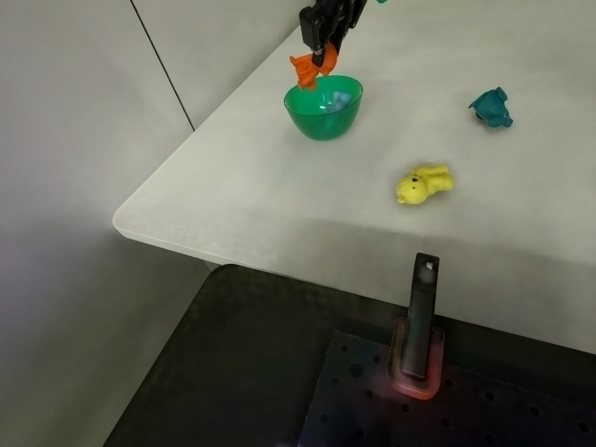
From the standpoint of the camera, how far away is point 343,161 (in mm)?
585

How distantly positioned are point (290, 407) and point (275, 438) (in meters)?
0.022

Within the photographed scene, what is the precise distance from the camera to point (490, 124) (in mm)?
548

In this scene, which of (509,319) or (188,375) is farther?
(509,319)

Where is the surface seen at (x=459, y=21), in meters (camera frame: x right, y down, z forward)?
(0.469, -0.589, 0.907)

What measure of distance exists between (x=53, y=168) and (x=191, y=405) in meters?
0.459

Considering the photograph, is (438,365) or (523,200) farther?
(523,200)

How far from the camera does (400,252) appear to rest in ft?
1.421

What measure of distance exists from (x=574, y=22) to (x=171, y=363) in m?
1.139

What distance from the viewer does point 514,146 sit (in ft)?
1.739

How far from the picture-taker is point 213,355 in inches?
10.93

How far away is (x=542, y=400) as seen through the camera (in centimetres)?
20.4

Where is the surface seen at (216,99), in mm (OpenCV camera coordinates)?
(-214, -323, 813)

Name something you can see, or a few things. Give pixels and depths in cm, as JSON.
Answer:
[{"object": "teal toy", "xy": [495, 104], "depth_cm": 54.8}, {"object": "yellow toy", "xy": [413, 187], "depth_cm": 46.0}, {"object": "orange toy", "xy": [306, 77], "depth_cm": 55.1}]

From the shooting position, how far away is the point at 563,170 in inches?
18.79

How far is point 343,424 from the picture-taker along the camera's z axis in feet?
0.708

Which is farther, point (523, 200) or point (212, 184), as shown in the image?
point (212, 184)

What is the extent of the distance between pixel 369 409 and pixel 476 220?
1.099 ft
